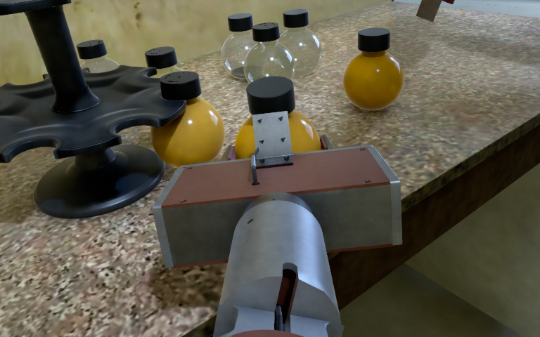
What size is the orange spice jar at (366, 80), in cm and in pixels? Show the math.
True span ≈ 8.0 cm
Opposite edges: (343, 80), (404, 80)
Apparent span = 404 − 343 = 61 px
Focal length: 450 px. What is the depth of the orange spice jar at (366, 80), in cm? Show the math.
Distance = focal length × true span / apparent span = 450 × 8.0 / 61 = 59.0 cm
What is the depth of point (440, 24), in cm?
96.1
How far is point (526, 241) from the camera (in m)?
1.06
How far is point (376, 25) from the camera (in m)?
1.00
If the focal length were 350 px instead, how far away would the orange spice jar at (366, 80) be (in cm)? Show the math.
Distance = focal length × true span / apparent span = 350 × 8.0 / 61 = 45.9 cm
